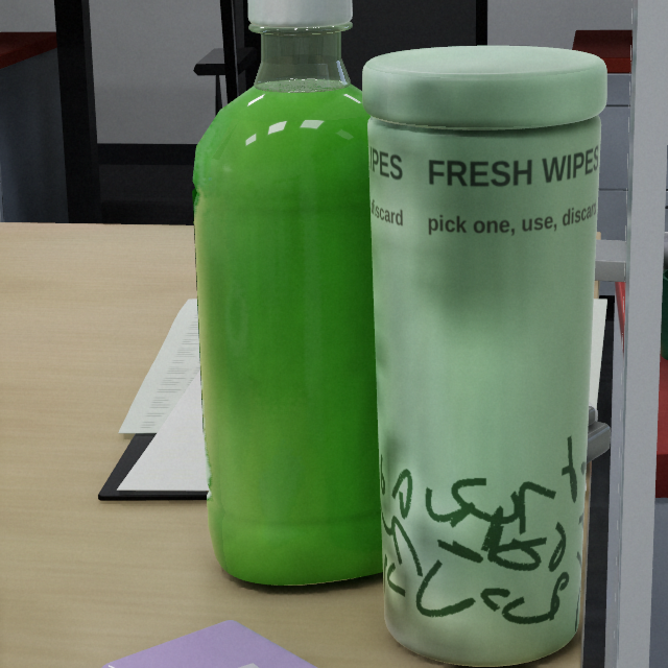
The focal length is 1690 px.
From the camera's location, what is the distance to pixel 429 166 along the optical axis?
1.503 feet

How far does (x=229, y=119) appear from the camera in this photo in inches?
20.65

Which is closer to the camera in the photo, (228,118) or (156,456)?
(228,118)

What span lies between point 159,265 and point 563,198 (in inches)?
21.81

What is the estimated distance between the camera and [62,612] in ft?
1.784

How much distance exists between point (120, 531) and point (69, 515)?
0.027 metres

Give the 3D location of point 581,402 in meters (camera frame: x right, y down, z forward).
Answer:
(0.072, 0.020, 0.490)

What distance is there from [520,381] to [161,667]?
13.2 cm

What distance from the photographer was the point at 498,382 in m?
0.472

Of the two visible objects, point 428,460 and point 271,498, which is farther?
point 271,498

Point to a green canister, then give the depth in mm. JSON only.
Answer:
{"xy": [461, 281], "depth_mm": 464}

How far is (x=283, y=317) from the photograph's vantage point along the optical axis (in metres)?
0.524

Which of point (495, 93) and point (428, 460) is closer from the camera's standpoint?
point (495, 93)

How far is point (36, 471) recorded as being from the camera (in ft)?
2.190

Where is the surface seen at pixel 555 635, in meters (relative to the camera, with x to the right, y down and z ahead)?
(0.066, 0.090, 0.504)

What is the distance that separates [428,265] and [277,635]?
5.28 inches

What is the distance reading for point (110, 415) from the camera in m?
0.731

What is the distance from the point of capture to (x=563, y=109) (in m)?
0.453
